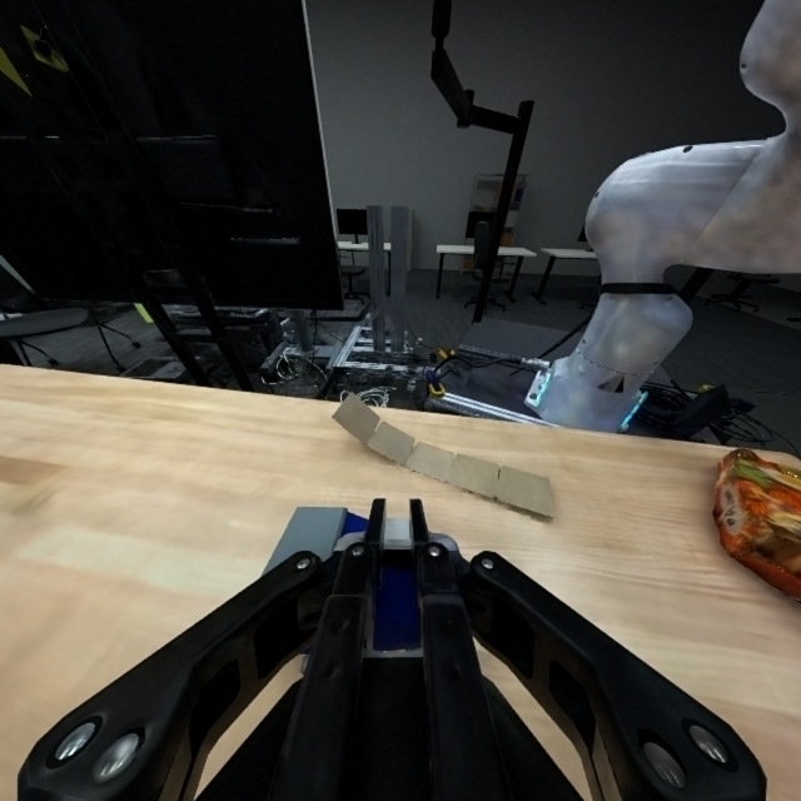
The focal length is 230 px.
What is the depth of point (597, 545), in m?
0.210
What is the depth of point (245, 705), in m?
0.064
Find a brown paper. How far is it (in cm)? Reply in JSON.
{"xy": [477, 477], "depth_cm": 25.5}
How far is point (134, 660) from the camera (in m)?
0.151
